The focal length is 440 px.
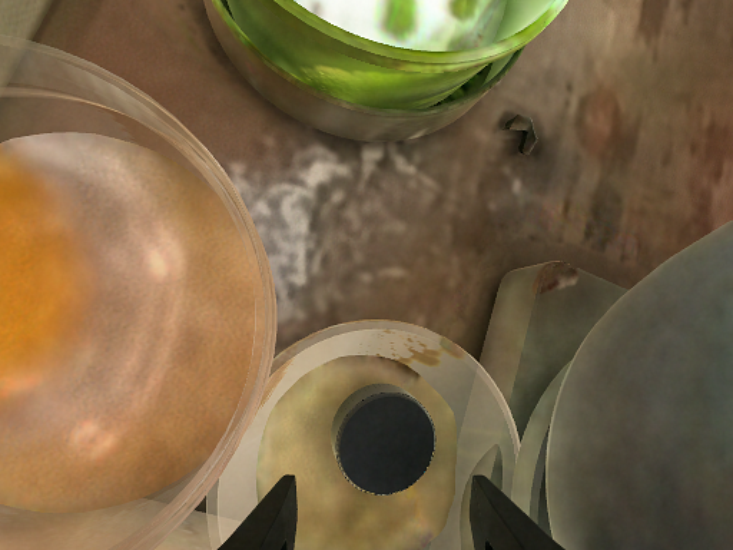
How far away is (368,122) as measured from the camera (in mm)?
188

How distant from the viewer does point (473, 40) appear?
8.20 inches

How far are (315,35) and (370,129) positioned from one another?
0.06 metres

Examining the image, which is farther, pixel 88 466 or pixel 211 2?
pixel 211 2

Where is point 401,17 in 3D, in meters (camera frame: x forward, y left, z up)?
(0.194, -0.016, 0.114)

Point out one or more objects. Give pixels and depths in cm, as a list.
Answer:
- dark bottle cap [374, 463]: 15.9 cm

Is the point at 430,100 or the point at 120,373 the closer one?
the point at 120,373

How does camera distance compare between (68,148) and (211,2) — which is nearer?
(68,148)

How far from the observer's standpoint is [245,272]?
0.13 metres

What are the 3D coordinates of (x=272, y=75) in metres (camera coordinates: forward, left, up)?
(0.176, 0.038, 0.080)

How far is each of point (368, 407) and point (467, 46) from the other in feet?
0.56

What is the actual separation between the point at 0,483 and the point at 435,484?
0.480ft

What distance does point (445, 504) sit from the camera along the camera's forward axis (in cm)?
18.0

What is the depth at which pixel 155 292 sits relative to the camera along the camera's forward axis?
0.13m

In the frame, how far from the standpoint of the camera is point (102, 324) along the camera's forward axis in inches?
4.90

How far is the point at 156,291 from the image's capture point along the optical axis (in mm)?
129

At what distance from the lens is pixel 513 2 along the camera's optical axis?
210 millimetres

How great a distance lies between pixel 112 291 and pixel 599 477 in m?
0.13
